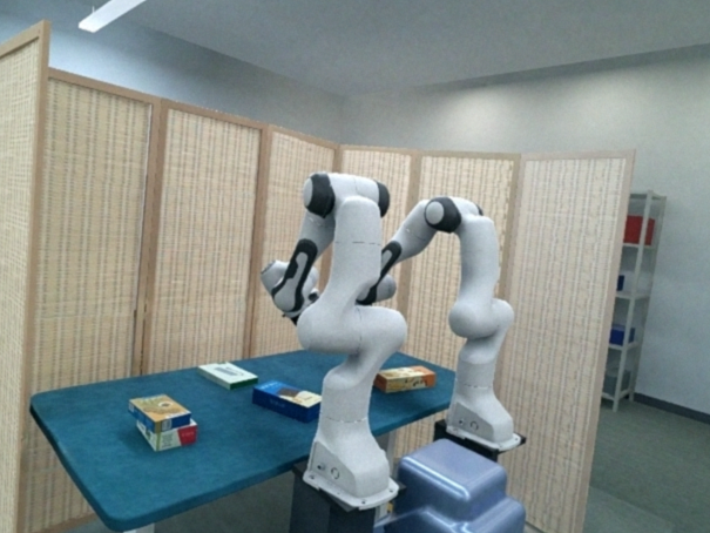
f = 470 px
Input: Find the distance between the surface at x=489, y=488 and the camera.
A: 110 cm
B: 62 cm
Output: A
Input: Find the distance between the surface at x=214, y=139 and the camera.
A: 353 cm
B: 201 cm
Output: B
Input: Find the distance between the surface at x=225, y=342 and the camera.
A: 219 cm
B: 368 cm
Output: A
Input: Find the distance between the surface at x=296, y=144 and the camera.
A: 56 cm
B: 230 cm
C: 28 cm
D: 114 cm
Output: B
Input: Find the distance between the surface at x=592, y=377 and the camera.
A: 126 cm
B: 81 cm
C: 53 cm
D: 194 cm
Output: D
Input: Find the distance between the surface at x=297, y=418 and the camera.
A: 78 cm
B: 239 cm
C: 136 cm
Output: C
Input: What's the camera depth reading for the surface at x=264, y=418?
A: 82 cm
B: 136 cm
Output: B
Input: Estimate how far the surface at x=264, y=418 lies from the surface at x=297, y=418 in the physical scene.
A: 3 cm
B: 2 cm
C: 9 cm
D: 6 cm
Output: C
